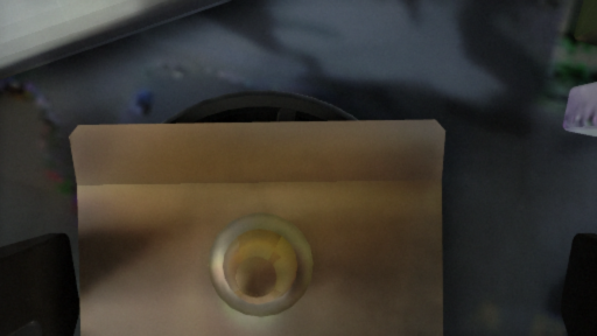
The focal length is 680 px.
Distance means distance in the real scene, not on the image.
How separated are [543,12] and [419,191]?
0.04 m

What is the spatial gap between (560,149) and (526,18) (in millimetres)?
23

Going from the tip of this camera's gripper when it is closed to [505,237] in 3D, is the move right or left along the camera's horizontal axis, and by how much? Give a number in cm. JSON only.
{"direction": "right", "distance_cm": 3.3}

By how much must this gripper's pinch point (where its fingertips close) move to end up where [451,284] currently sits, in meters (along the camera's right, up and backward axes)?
(0.023, -0.004, -0.013)

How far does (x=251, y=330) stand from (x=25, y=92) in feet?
0.19

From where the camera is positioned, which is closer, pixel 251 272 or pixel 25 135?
pixel 251 272

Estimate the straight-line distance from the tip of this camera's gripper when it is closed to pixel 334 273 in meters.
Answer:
0.009

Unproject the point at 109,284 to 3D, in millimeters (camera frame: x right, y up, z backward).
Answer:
(-27, -16, -96)

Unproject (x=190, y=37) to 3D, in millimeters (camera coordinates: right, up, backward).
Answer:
(-19, 22, -117)

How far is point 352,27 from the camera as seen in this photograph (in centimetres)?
11.7

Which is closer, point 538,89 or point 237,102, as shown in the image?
point 237,102

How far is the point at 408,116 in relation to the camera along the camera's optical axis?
0.386 feet

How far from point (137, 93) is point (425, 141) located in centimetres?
5.2

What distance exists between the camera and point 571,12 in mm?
117

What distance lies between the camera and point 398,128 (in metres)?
0.09

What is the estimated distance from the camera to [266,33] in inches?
4.62

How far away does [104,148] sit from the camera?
0.09m

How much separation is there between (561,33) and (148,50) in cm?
7.1

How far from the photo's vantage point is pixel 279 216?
0.313 feet

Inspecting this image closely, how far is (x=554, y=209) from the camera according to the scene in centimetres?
11.8

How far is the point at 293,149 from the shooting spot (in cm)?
9.3

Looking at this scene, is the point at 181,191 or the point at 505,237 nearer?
the point at 181,191

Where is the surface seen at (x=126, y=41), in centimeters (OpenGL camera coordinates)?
(-3.0, 2.2, -11.8)

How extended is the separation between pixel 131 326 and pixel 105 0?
47mm
